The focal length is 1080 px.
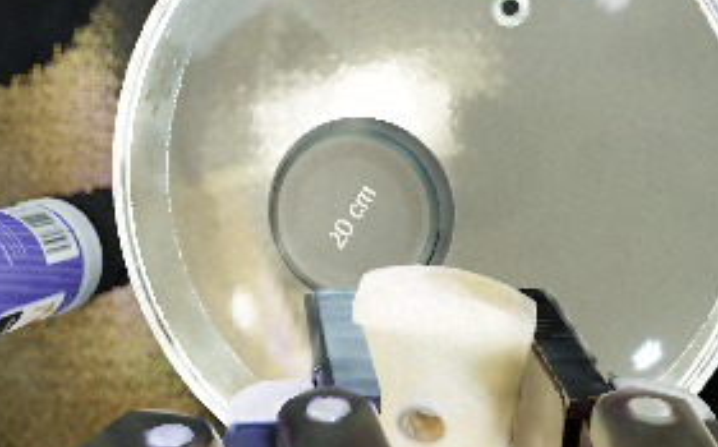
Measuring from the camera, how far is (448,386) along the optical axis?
155mm

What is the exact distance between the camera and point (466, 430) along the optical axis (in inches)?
6.23

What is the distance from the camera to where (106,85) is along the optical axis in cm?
40.1

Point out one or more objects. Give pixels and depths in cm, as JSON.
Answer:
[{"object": "purple spice bottle", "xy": [54, 251], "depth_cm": 38.1}]

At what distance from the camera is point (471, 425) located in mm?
158

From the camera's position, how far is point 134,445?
4.49 inches

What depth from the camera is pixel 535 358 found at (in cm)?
14.9

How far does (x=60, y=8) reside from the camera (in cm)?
40.2

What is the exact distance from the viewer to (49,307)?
385 millimetres
